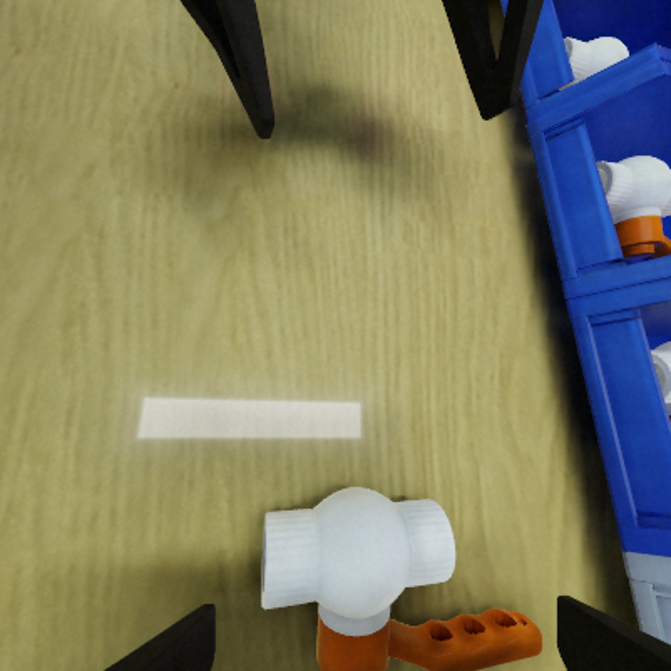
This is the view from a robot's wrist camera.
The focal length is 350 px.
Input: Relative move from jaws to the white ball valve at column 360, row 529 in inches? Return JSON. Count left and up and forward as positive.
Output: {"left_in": 0.2, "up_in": 0.3, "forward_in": 1.2}
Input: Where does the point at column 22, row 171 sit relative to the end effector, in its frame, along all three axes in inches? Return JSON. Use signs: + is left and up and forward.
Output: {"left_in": 6.5, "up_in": 5.9, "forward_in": 3.0}
